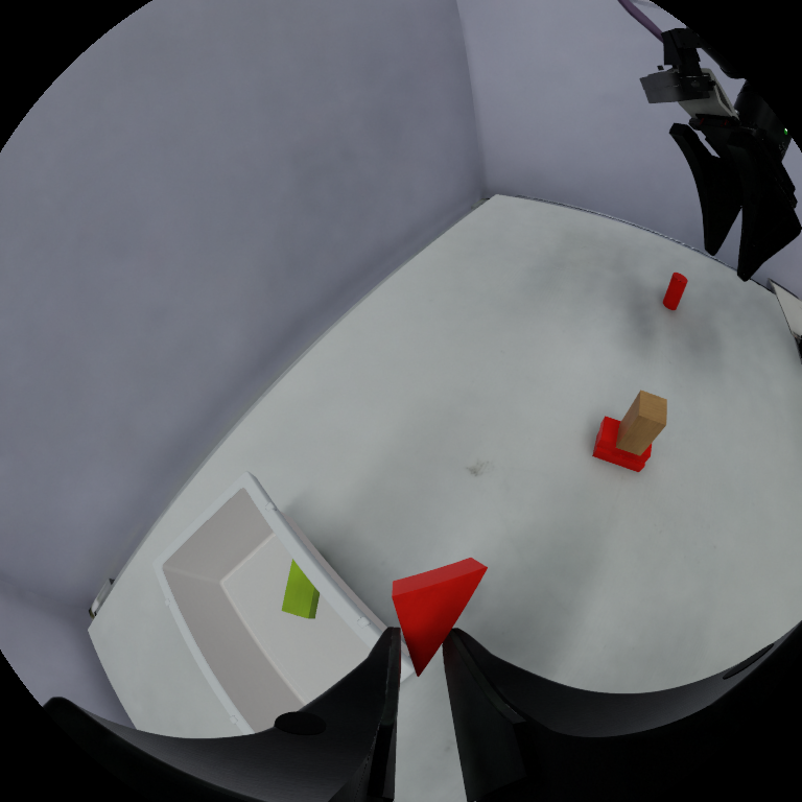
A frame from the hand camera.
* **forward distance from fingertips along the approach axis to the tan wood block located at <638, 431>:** 0.118 m.
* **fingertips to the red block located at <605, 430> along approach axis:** 0.155 m.
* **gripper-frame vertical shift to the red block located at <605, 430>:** Up 0.009 m.
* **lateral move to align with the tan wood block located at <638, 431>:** Right 0.173 m.
